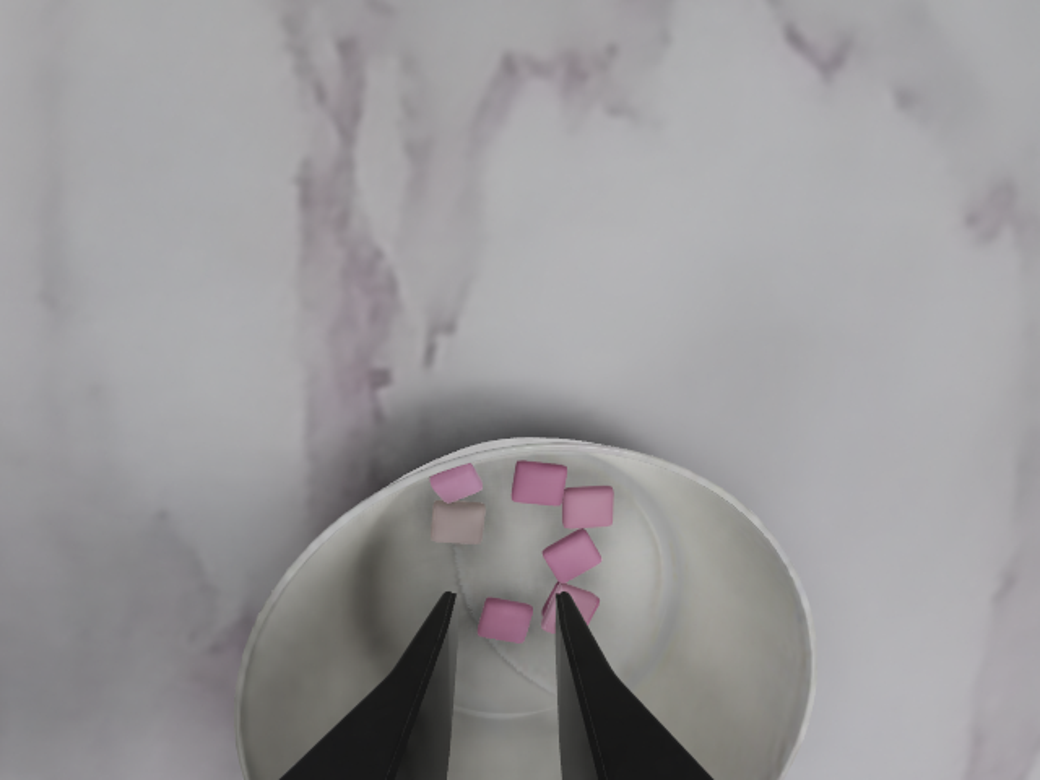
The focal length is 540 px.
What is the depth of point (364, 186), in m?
0.134
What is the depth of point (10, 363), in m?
0.134
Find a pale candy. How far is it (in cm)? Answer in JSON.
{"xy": [467, 520], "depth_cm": 14.6}
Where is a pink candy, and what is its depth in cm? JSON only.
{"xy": [512, 629], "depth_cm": 15.4}
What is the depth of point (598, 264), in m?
0.144
